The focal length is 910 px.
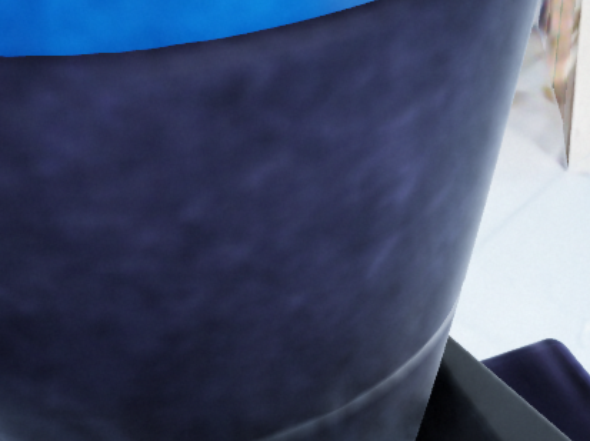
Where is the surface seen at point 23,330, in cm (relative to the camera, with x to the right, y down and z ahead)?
(-1.7, 0.7, 5.6)

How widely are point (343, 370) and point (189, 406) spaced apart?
0.041ft

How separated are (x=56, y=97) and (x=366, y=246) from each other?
0.081 ft

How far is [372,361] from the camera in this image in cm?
7.1

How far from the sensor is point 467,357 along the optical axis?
99 mm

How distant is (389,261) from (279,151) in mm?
16

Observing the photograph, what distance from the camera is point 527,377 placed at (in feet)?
0.565

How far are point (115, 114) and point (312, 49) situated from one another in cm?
1.0

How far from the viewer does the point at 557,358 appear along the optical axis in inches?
6.93

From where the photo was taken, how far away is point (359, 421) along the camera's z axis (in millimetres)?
77

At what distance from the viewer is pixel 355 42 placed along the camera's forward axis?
0.047m

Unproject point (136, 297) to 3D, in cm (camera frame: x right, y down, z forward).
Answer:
(-1.0, 0.5, 5.4)

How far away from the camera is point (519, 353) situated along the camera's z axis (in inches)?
6.93

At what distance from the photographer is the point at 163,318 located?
0.056 meters

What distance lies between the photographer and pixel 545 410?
0.551 ft

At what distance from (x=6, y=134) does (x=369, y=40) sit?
1.9 cm

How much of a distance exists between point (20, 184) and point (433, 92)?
0.079ft

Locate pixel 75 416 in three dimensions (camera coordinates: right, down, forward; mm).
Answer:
(-15, 14, 62)
